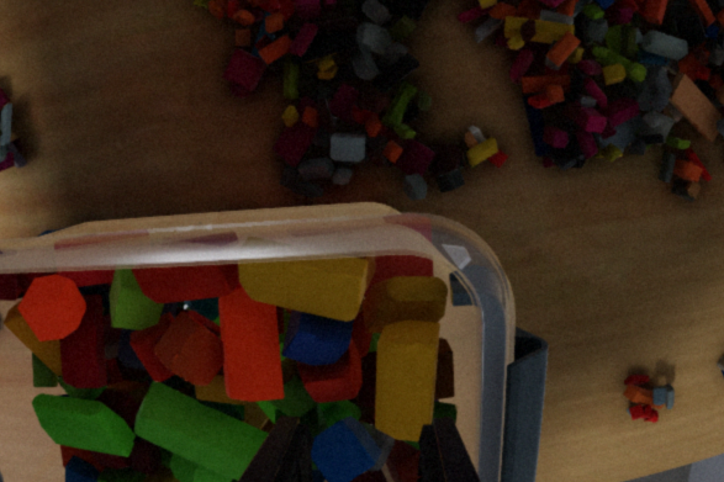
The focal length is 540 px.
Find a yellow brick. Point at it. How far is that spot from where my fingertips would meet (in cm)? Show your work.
Where the fingertips would meet: at (366, 481), depth ≈ 9.7 cm
Yellow brick: at (405, 359), depth ≈ 17.6 cm
Ahead = object depth − fingertip depth = 17.6 − 9.7 = 7.9 cm
Right of the fingertips ≈ 1.0 cm
Down from the fingertips ≈ -0.5 cm
Distance = √(ahead² + right² + down²) = √(7.9² + 1.0² + (-0.5)²) = 8.0 cm
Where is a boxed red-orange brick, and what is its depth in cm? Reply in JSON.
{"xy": [63, 313], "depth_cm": 18.3}
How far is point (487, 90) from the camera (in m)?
0.266
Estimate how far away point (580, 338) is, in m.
0.306
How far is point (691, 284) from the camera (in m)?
0.298
